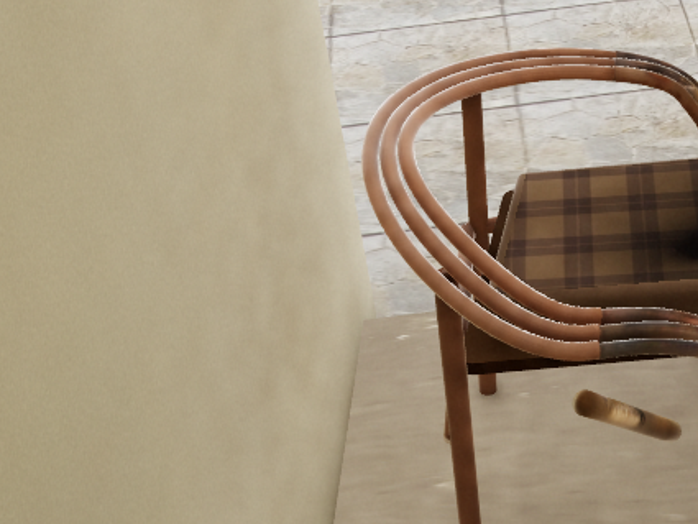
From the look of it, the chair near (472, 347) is 6.5 feet from the camera.
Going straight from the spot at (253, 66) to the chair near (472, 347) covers 1.5 feet.
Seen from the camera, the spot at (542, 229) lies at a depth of 6.8 feet.
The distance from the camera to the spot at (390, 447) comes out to 7.7 feet.
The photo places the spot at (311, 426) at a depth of 7.0 feet.
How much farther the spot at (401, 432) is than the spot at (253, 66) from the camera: 1.5 feet.
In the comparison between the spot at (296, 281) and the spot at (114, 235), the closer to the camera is the spot at (114, 235).
